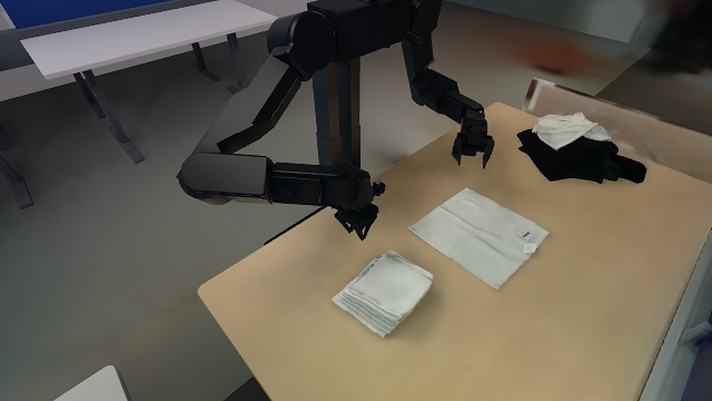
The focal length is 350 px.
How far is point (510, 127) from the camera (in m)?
1.502
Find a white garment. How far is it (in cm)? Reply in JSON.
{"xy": [564, 126], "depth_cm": 131.2}
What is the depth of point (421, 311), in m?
0.875
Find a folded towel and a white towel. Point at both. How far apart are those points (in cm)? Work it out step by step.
Folded towel: pixel (384, 280), depth ≈ 85.8 cm
White towel: pixel (492, 244), depth ≈ 102.9 cm
Offset across the image ≈ 33.7 cm
Depth offset = 102.9 - 85.8 = 17.1 cm
Straight-line distance = √(offset across the image² + depth offset²) = √(33.7² + 17.1²) = 37.8 cm
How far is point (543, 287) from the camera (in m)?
0.922
